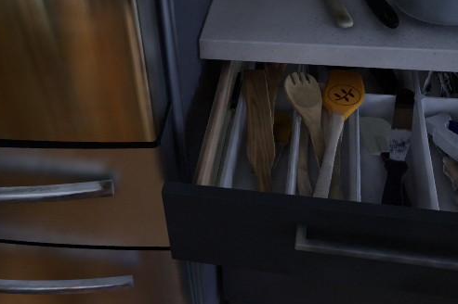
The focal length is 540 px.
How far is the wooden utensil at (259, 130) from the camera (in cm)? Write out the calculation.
True span ~ 4.0 cm
Opposite edges: (248, 131), (273, 130)
Span in the image = sqrt((273 - 248)**2 + (131 - 130)**2) = 25 px
Distance from the camera = focal length * true span / span in the image = 540 * 4.0 / 25 = 86.4 cm
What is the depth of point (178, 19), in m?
0.739
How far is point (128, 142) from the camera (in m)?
0.760
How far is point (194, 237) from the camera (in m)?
0.737
